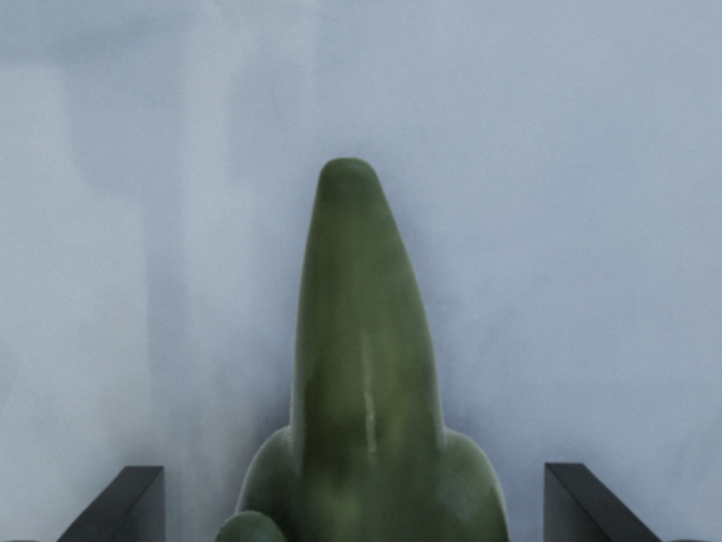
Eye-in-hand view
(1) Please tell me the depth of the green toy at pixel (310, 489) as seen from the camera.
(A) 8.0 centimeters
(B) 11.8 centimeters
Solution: (B) 11.8 centimeters
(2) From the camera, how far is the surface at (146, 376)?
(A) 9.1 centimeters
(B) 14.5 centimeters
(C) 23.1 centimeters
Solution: (B) 14.5 centimeters
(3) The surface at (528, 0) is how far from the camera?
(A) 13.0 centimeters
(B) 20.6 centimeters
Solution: (A) 13.0 centimeters
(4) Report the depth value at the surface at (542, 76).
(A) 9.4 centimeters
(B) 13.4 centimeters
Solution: (B) 13.4 centimeters
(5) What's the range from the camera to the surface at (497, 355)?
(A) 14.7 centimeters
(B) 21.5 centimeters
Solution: (A) 14.7 centimeters
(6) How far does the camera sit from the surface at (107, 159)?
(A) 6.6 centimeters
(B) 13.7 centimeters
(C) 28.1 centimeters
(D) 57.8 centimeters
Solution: (B) 13.7 centimeters
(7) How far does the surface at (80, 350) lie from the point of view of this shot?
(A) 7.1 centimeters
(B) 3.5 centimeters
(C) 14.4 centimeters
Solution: (C) 14.4 centimeters
